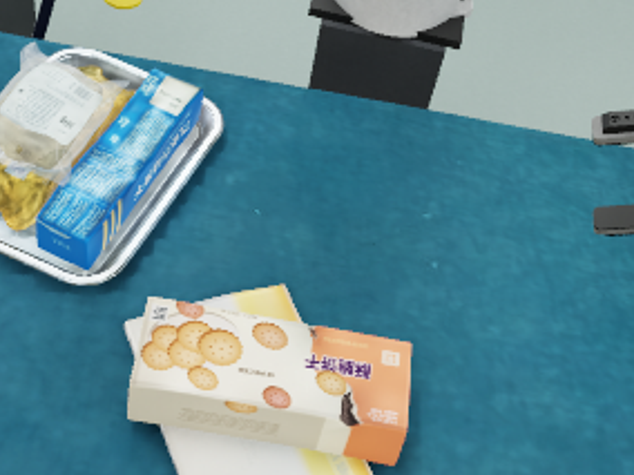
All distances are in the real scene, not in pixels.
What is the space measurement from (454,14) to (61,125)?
488mm

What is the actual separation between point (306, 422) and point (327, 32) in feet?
1.764

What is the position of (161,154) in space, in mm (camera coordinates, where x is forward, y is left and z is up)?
(1078, 143, 74)

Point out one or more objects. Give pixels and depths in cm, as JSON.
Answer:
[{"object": "silver tray", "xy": [152, 206], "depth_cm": 106.5}, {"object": "blue biscuit box", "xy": [101, 210], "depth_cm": 100.3}]

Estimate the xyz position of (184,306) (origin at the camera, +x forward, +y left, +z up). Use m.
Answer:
(0.928, 0.107, -0.057)

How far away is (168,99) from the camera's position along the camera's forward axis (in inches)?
43.20

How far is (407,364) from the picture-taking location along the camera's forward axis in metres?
0.930

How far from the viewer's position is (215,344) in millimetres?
909

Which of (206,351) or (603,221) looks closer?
(603,221)

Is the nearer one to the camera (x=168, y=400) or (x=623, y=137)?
(x=623, y=137)

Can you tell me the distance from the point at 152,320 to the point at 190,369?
0.054 metres

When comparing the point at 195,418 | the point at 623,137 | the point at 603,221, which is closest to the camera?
the point at 623,137

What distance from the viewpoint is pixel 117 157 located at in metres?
1.047

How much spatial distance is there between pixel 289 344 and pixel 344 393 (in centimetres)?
6.1

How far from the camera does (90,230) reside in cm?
98.8

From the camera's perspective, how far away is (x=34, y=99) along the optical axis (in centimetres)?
103.5

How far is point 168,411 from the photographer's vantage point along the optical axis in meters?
0.897

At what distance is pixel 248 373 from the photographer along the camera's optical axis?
89.7 cm
